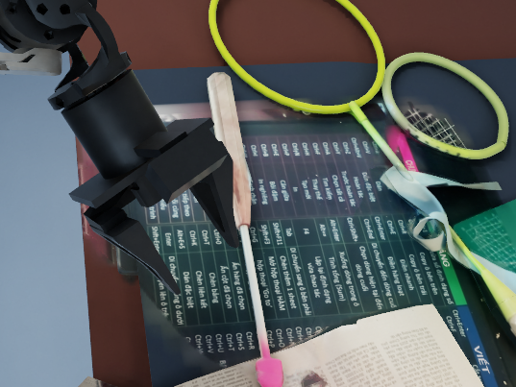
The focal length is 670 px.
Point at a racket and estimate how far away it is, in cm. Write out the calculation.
Location: (461, 154)
Edges: (384, 75), (507, 137)
Size in the image = √((507 - 384)² + (137 - 75)²) = 138 px
Physical size ≈ 15.6 cm
Depth = focal length · physical size / size in the image = 670 · 15.6 / 138 = 75.7 cm
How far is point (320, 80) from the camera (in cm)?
78.8
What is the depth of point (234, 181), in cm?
66.0
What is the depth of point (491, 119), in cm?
79.2
